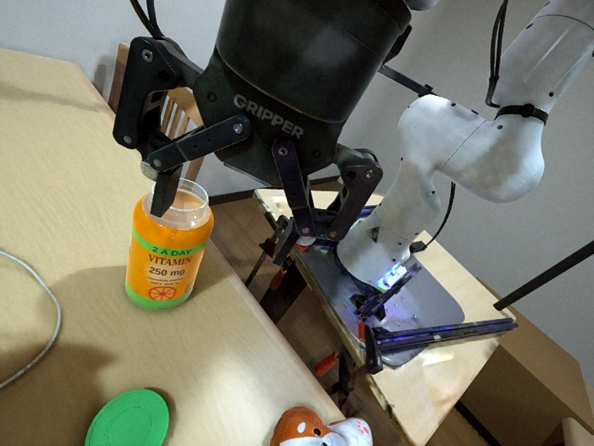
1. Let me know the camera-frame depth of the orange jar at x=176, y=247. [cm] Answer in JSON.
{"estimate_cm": 29.0}
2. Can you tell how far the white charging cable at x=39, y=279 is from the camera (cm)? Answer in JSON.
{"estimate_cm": 32.6}
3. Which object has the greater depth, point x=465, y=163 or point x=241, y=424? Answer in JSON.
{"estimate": "point x=465, y=163"}
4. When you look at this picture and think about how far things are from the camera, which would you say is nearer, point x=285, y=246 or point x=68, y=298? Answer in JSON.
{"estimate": "point x=285, y=246"}
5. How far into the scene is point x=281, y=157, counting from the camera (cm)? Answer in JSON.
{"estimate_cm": 14.0}
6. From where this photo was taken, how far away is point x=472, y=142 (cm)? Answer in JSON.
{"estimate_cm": 42.3}
